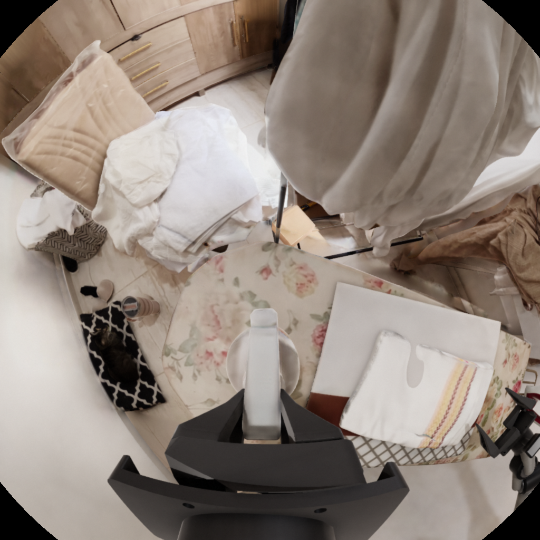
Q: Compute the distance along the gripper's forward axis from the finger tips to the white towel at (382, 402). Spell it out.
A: one hundred sixty-three millimetres
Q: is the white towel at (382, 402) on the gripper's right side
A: yes
